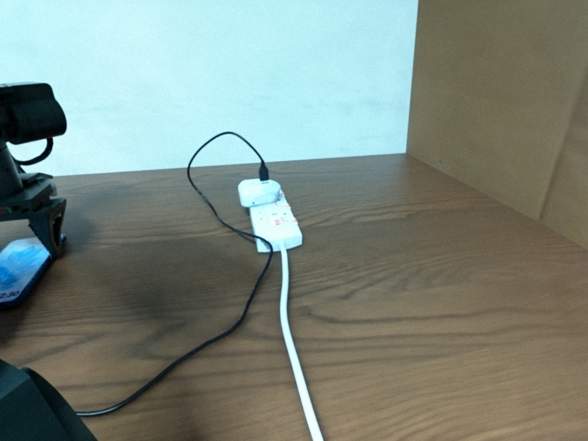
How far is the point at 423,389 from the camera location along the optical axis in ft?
0.965

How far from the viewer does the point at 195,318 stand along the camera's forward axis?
1.222 ft

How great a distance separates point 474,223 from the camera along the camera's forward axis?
1.829 ft

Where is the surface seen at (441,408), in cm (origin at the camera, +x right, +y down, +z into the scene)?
(12.1, 15.4, 27.9)

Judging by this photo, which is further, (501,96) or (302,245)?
(501,96)

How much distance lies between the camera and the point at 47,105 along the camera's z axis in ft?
1.444

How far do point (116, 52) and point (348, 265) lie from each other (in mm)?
632

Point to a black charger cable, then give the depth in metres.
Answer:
(161, 375), 0.304 metres

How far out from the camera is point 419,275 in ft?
1.432

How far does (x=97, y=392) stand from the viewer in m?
0.294

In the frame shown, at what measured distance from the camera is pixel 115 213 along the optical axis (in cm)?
60.1

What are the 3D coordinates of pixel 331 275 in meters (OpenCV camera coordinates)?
(0.049, 0.071, 0.438)

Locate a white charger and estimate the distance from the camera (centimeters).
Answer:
[256,190], 55.0 centimeters

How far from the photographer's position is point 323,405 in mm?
282

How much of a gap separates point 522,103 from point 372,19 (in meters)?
0.373

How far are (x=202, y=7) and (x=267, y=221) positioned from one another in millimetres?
478

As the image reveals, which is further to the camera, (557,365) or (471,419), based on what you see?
(557,365)

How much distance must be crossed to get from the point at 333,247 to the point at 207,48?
51.4 centimetres

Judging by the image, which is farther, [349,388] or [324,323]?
[324,323]
